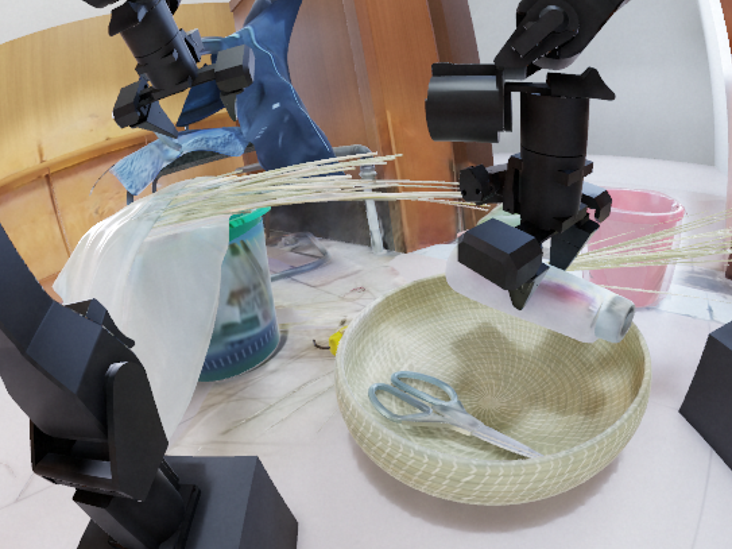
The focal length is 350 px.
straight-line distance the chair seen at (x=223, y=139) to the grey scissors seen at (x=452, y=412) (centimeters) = 73.1
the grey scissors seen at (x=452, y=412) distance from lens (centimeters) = 33.9
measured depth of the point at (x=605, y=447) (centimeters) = 19.2
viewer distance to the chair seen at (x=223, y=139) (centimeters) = 71.7
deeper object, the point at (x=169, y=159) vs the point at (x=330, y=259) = point at (x=330, y=259)
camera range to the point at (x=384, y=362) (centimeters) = 44.8
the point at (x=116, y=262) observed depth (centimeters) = 35.8
